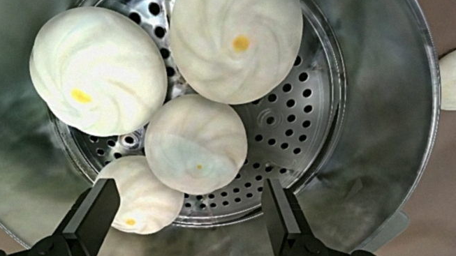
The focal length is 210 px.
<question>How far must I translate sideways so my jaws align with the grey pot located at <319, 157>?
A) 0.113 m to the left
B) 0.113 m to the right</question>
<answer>B)</answer>
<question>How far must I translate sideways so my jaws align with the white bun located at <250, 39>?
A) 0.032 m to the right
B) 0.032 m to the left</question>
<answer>A)</answer>
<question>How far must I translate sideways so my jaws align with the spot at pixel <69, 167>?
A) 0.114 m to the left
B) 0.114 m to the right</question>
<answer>A)</answer>
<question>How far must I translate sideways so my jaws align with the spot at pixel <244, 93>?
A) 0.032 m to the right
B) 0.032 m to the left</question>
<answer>A)</answer>
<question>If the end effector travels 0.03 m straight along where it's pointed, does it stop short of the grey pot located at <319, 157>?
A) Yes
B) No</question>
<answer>A)</answer>
